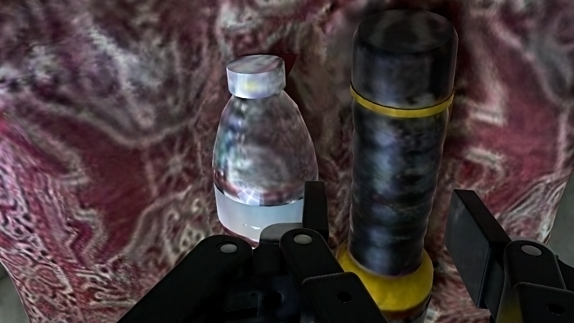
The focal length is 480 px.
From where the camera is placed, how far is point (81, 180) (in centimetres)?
25.1

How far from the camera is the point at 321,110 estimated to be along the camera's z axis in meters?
0.279

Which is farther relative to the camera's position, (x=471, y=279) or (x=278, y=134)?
(x=278, y=134)

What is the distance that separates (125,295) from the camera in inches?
12.88

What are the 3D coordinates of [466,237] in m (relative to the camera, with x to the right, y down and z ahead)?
(0.055, 0.023, 0.148)

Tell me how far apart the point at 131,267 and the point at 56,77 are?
0.422ft

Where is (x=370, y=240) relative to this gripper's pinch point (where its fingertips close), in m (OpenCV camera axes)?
(0.015, 0.028, 0.111)

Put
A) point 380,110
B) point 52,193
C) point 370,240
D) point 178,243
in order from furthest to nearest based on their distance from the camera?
point 178,243 > point 370,240 > point 52,193 > point 380,110

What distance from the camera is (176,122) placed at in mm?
271

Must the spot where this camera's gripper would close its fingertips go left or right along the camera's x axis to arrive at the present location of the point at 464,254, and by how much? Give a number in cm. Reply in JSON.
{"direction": "right", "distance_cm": 2.0}

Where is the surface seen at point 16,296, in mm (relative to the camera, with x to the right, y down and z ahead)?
(-289, 144, 516)

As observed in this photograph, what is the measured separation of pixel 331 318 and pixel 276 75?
0.164 m

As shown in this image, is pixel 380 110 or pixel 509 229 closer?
pixel 380 110

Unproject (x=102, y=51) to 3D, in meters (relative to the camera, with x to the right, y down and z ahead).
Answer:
(-0.089, -0.053, 0.233)

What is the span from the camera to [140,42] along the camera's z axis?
0.785 feet

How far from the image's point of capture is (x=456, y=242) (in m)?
0.157

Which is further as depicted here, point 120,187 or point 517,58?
point 120,187

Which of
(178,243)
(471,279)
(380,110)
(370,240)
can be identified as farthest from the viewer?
(178,243)

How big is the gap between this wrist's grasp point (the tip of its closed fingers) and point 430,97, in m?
0.075

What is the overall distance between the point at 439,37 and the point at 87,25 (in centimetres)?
16.1

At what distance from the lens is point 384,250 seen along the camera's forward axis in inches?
11.06

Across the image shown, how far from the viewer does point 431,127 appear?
0.752ft

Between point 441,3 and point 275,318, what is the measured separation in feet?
0.620

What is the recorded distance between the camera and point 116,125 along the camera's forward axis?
251mm

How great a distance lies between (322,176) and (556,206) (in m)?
0.138

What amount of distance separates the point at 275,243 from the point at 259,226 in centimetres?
13.6

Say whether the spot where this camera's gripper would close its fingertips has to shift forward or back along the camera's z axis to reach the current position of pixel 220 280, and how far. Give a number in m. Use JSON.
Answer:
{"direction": "back", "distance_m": 0.063}
